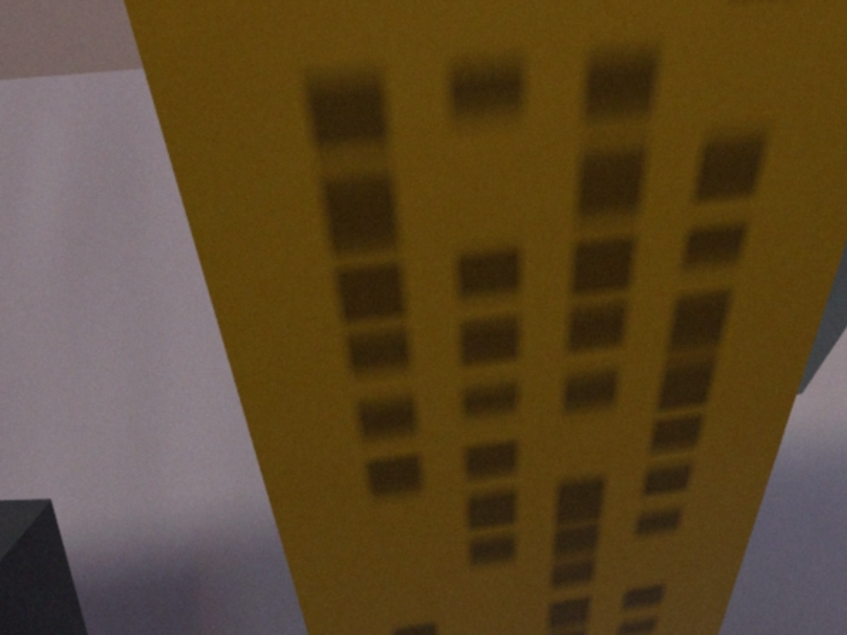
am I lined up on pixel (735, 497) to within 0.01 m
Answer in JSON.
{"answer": false}
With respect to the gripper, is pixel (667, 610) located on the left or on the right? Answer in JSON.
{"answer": "right"}
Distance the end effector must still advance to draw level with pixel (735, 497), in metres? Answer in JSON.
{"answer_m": 0.02}
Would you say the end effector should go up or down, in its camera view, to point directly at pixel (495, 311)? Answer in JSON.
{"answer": "up"}
